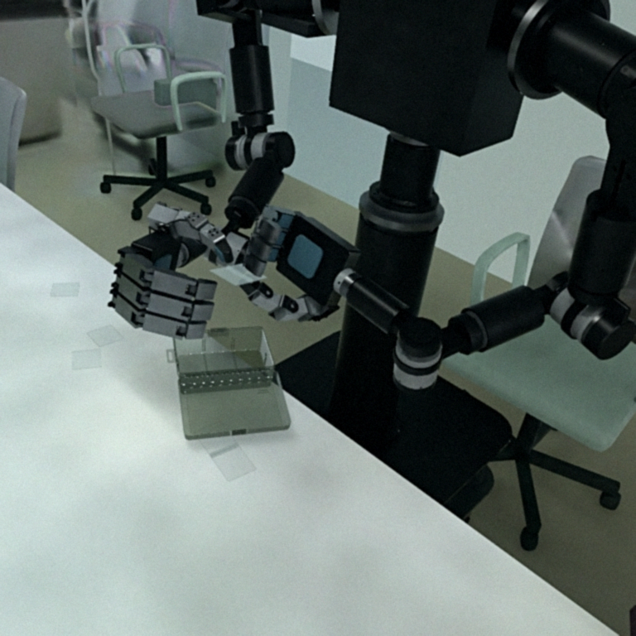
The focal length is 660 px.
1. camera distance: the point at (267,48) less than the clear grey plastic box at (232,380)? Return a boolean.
false
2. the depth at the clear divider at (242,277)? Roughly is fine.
1.0 meters
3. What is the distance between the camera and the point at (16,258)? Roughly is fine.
1.4 meters
